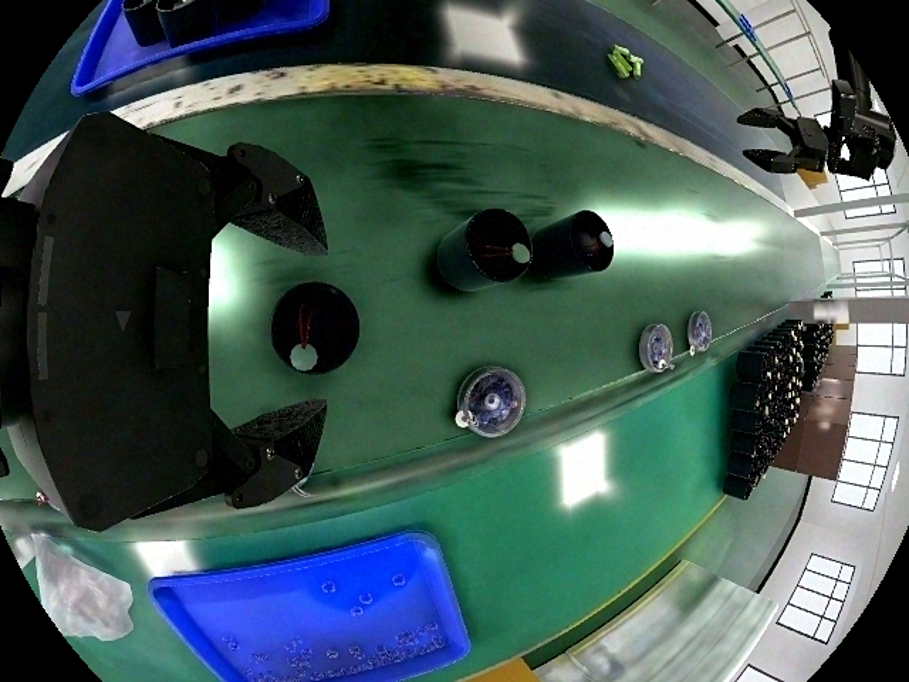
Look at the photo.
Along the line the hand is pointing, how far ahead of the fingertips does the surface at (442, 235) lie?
12.8 centimetres
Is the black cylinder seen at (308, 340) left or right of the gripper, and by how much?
2.9 centimetres to the left
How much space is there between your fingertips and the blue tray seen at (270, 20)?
39.0 centimetres
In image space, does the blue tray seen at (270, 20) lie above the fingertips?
yes
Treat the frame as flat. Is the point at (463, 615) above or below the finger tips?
below
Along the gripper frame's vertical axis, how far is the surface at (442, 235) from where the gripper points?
9.2 centimetres up
